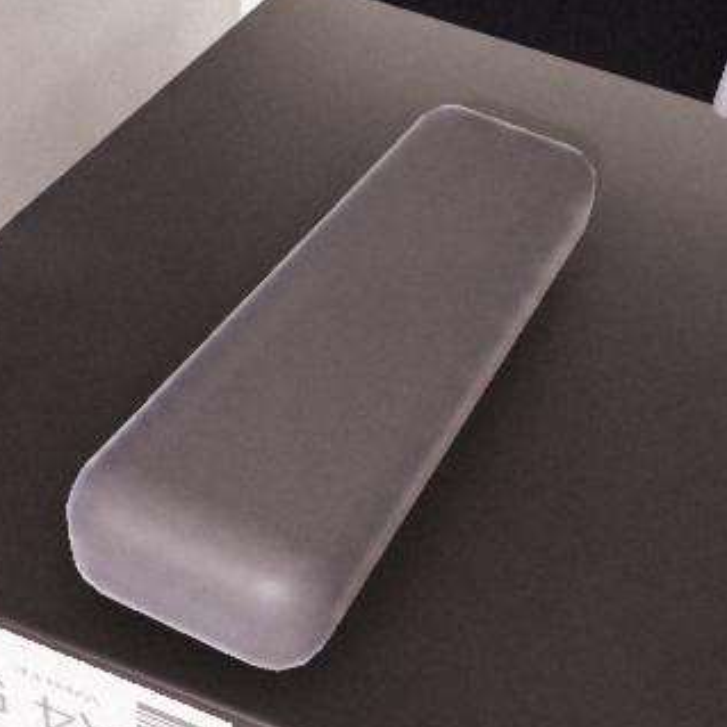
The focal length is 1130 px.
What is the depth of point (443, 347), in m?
0.230
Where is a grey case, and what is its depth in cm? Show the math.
Location: (374, 320)
Endpoints: (238, 307), (452, 441)
Size in pixels = sqrt((452 - 238)**2 + (441 - 307)**2) = 252 px
Actual size ~ 5.1 cm
Distance = focal length * actual size / size in pixels = 1130 * 5.1 / 252 = 22.9 cm
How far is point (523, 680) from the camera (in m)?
0.213
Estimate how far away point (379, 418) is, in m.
0.212
